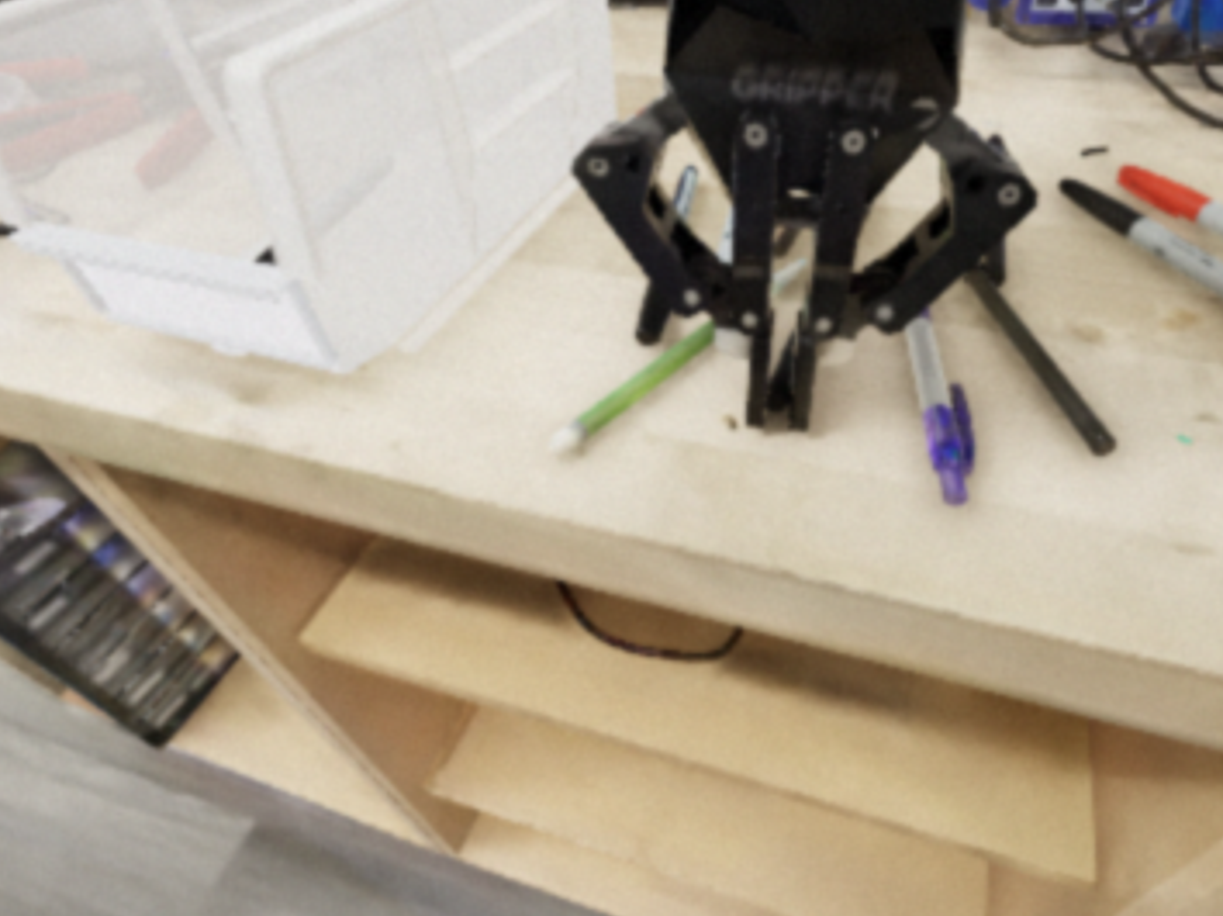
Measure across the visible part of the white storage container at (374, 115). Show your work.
Physical span ≈ 27.7 cm
Edges: (8, 238), (611, 54)
Span in the image = √((611 - 8)² + (238 - 54)²) = 630 px
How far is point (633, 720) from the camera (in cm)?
50.1
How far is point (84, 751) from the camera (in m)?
1.122
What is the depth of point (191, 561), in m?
0.462
